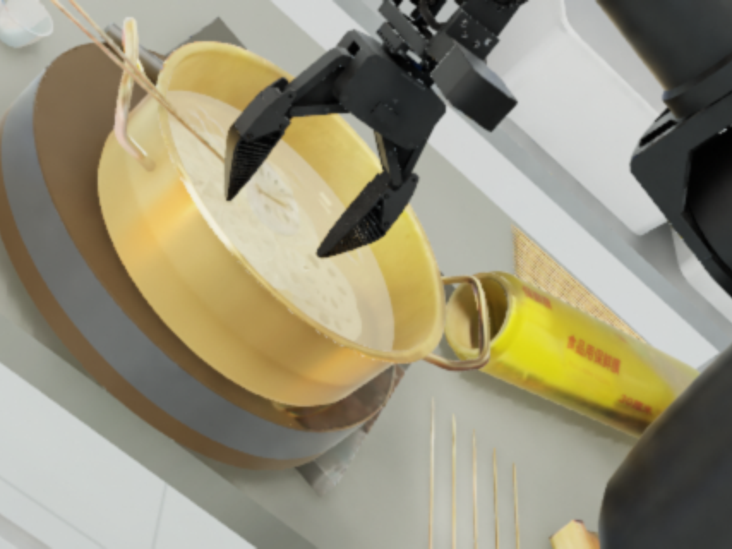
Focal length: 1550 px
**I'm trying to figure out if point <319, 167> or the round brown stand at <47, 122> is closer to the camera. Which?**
round brown stand at <47, 122>

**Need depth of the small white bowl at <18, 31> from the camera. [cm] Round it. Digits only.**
136

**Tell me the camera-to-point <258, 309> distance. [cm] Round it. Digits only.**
111

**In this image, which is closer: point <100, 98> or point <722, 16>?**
point <722, 16>

